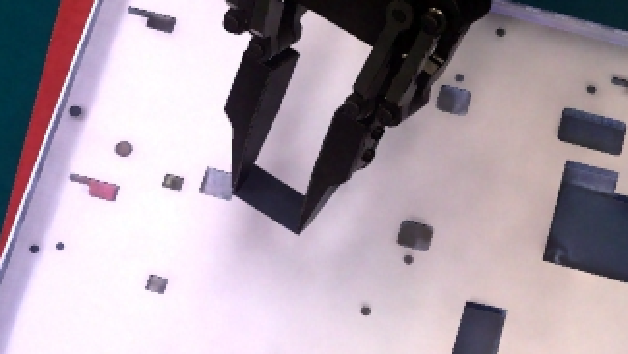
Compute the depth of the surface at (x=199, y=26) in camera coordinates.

Roughly 42.1 inches

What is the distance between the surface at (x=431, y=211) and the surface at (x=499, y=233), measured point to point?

Roughly 1.1 inches

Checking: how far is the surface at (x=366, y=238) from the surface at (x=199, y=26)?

Roughly 4.7 inches

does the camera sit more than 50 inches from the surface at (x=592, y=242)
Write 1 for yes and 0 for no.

0

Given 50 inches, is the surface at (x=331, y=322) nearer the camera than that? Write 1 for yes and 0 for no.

1

